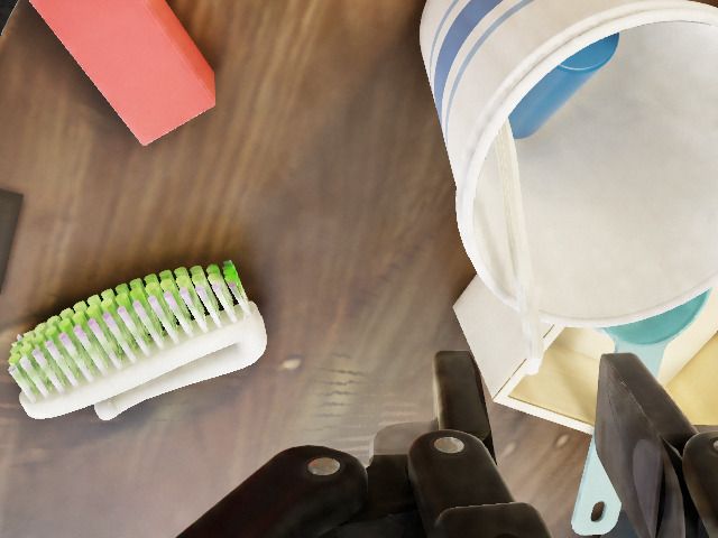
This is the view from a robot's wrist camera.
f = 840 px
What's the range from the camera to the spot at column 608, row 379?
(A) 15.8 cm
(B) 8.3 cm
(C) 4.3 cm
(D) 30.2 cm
A
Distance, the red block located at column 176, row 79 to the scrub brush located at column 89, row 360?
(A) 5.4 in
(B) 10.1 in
A
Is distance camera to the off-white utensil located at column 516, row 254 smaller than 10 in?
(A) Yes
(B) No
A
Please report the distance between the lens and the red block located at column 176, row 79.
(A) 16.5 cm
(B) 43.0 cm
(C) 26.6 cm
C
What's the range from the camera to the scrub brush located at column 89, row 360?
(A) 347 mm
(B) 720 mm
A
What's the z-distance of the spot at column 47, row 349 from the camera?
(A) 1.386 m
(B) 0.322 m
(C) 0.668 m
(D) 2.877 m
B
